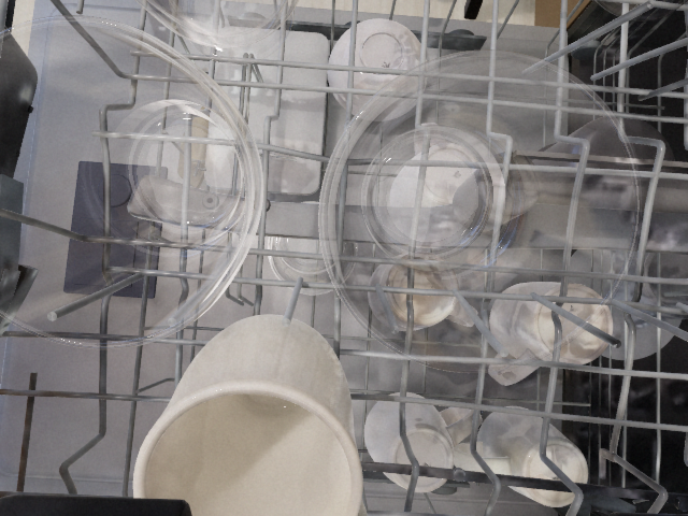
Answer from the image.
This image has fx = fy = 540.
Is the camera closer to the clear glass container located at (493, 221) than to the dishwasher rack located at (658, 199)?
yep

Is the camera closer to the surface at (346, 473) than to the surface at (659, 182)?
yep

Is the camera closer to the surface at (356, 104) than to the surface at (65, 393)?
nope

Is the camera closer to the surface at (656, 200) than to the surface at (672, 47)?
nope

